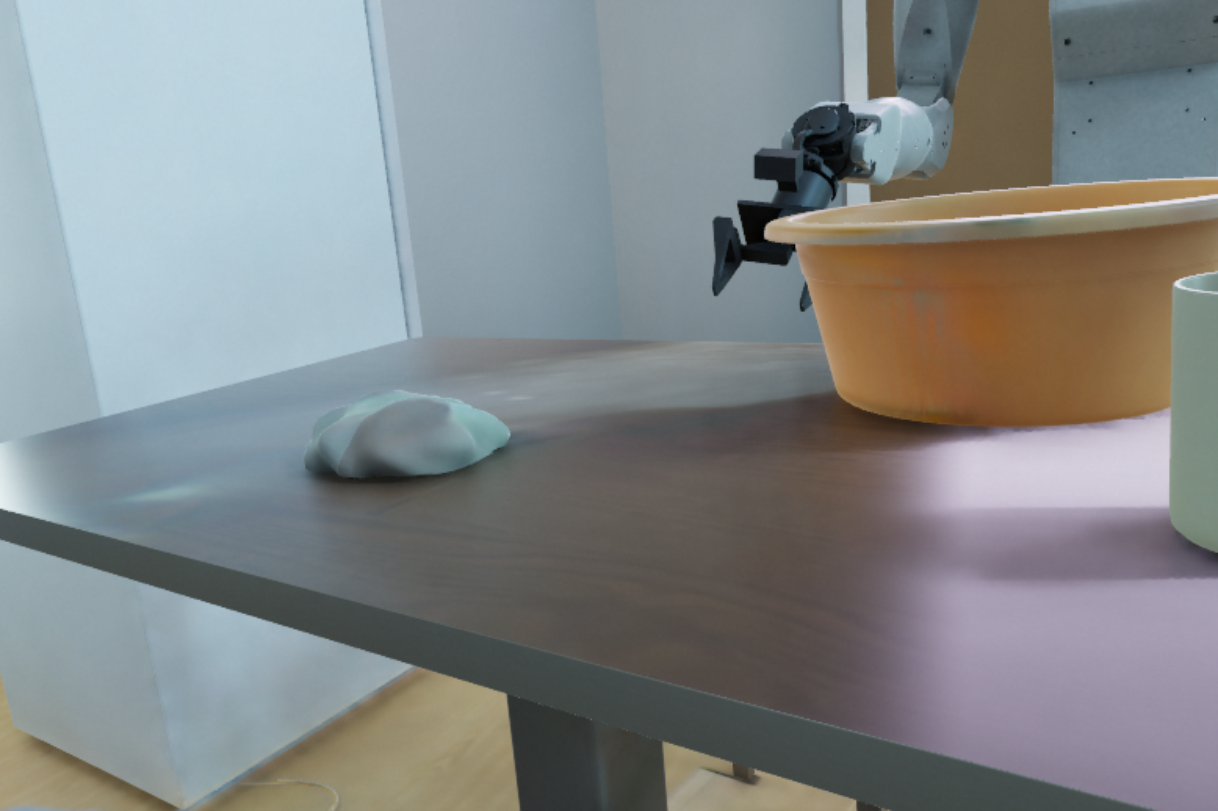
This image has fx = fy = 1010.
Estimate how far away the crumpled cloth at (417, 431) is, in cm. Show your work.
Physical span ≈ 12.7 cm
Endpoints: (311, 436), (508, 428)
Apparent span = √((508 − 311)² + (436 − 428)²) = 197 px
Depth = focal length × physical span / apparent span = 1010 × 12.7 / 197 = 65.1 cm
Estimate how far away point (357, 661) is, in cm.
185.7
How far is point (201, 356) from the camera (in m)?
1.55
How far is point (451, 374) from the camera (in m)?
0.93
